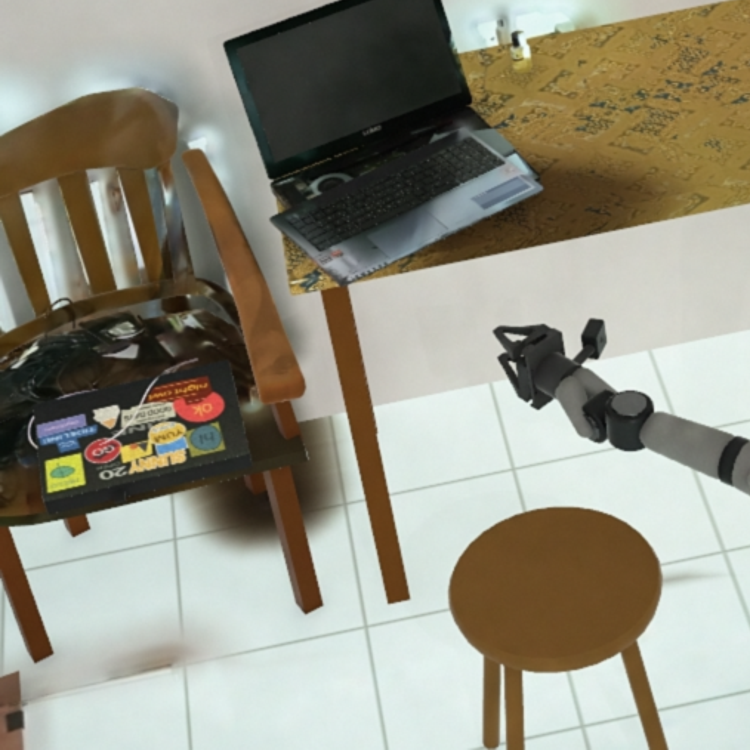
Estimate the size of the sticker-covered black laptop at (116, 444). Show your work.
Real size ≈ 33.5 cm
Edge pixels: (38, 462), (240, 416)
Size in the image = √((240 − 38)² + (462 − 416)²) = 207 px
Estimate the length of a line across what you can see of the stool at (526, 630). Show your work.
Real size ≈ 25.9 cm
Edge pixels: (461, 633), (646, 627)
Size in the image = √((646 − 461)² + (633 − 627)²) = 185 px
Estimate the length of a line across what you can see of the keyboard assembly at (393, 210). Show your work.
Real size ≈ 36.2 cm
Edge pixels: (305, 253), (505, 158)
Size in the image = √((505 − 305)² + (253 − 158)²) = 221 px
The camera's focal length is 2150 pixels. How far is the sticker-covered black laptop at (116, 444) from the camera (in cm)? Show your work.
Depth = focal length × real size / size in the image = 2150 × 33.5 / 207 = 347.9 cm
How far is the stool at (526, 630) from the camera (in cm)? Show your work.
Depth = focal length × real size / size in the image = 2150 × 25.9 / 185 = 301.0 cm
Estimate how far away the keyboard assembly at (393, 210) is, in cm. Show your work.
Depth = focal length × real size / size in the image = 2150 × 36.2 / 221 = 352.2 cm
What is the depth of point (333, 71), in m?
3.440
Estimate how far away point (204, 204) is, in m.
3.521
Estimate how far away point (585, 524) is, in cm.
315.8
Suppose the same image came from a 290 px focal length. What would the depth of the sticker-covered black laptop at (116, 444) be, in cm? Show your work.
Depth = focal length × real size / size in the image = 290 × 33.5 / 207 = 46.9 cm
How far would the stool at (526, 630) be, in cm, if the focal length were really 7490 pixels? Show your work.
Depth = focal length × real size / size in the image = 7490 × 25.9 / 185 = 1048.6 cm
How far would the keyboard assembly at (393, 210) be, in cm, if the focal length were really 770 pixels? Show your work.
Depth = focal length × real size / size in the image = 770 × 36.2 / 221 = 126.1 cm
